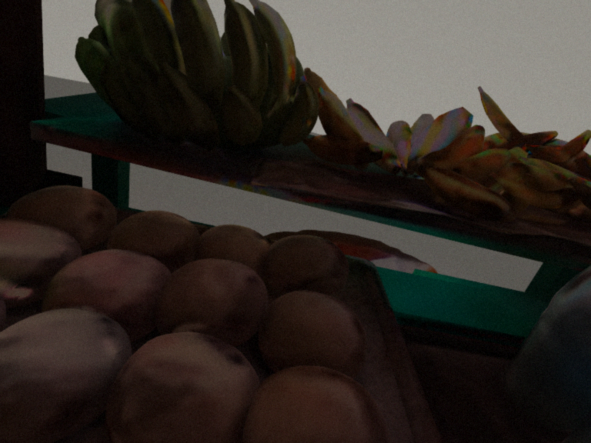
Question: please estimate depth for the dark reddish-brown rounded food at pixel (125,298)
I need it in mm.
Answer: Approx. 203 mm.

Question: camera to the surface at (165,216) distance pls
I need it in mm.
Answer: Approx. 290 mm.

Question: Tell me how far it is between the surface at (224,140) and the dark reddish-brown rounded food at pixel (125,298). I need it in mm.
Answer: Approx. 189 mm.

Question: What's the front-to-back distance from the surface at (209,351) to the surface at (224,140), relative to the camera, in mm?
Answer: Approx. 164 mm.

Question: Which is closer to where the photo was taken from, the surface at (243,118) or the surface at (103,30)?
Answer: The surface at (243,118).

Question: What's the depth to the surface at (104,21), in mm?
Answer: Approx. 316 mm.

